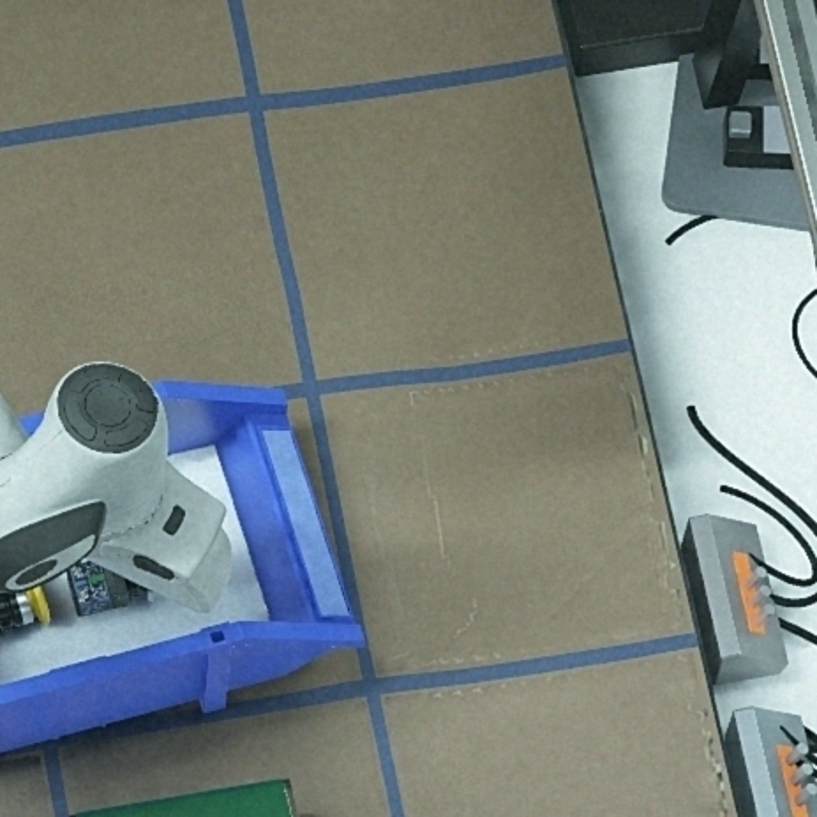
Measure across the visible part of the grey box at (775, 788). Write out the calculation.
Physical size ≈ 5.9 cm
Edges: (737, 797), (815, 779)
Size in the image = sqrt((815 - 737)^2 + (797 - 779)^2) = 80 px
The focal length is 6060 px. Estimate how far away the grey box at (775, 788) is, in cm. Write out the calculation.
Distance = focal length * physical size / size in the image = 6060 * 5.9 / 80 = 446.9 cm
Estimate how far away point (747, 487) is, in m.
4.62
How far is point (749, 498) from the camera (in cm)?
460.5
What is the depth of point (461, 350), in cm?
455.6
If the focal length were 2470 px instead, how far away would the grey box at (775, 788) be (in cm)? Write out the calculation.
Distance = focal length * physical size / size in the image = 2470 * 5.9 / 80 = 182.2 cm
